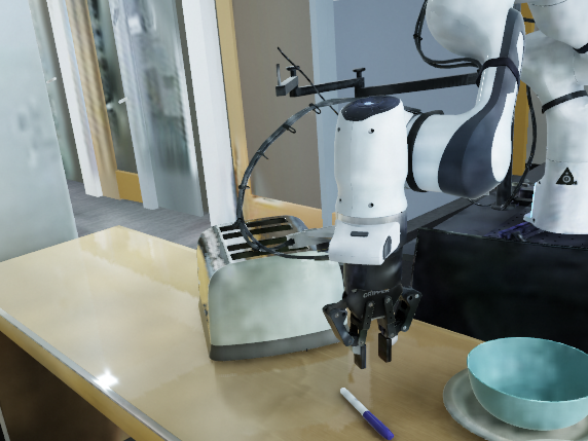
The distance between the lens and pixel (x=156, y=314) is 130.1 centimetres.
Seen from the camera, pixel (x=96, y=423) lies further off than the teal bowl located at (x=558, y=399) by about 97.2 centimetres.
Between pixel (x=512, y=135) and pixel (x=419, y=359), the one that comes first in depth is pixel (x=419, y=359).
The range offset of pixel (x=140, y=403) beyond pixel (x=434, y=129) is 18.7 centimetres.
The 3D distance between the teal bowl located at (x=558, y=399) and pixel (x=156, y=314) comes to 77.8 centimetres.
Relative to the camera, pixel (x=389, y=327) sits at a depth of 84.9 centimetres.
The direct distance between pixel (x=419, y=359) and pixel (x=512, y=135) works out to 76.8 centimetres.
